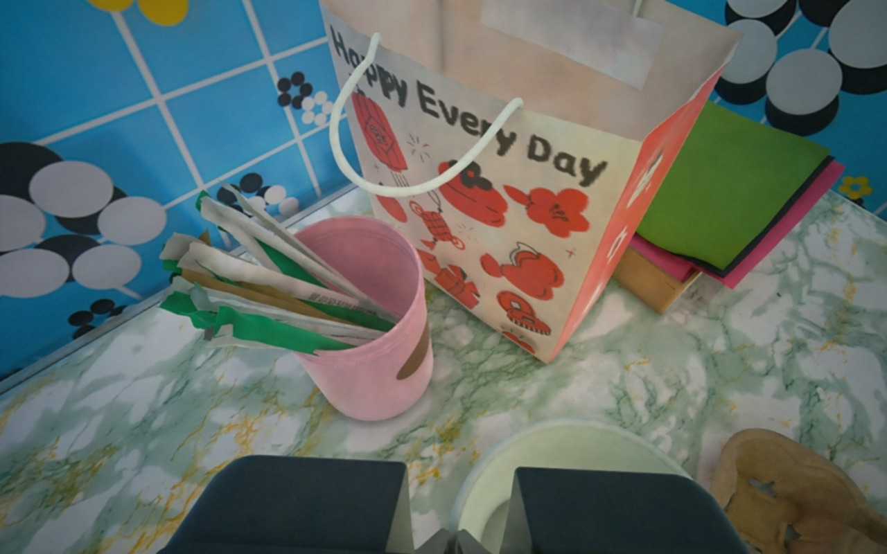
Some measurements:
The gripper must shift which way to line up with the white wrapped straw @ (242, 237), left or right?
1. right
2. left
2
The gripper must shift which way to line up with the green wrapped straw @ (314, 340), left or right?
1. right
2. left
2
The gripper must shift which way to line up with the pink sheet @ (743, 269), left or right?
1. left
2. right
2
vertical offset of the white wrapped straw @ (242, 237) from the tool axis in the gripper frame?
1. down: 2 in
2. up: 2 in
2
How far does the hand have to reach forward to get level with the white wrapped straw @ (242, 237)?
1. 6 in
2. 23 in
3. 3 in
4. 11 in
1
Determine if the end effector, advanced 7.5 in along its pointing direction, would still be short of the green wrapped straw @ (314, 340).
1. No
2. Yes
1
